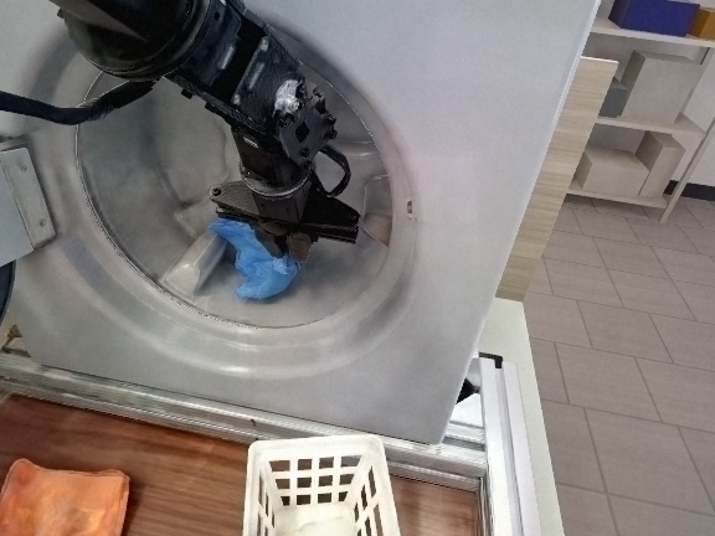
Question: The surface at [214, 443] is how far from the camera?
Answer: 41.6 centimetres.

Question: The white basket seen at [324, 516] is how far from the camera?
Answer: 37.2 centimetres.

Question: The surface at [350, 530] is how far from the camera?
Answer: 36.6 centimetres.

Question: The surface at [330, 513] is how far from the camera?
Answer: 37.5 centimetres.

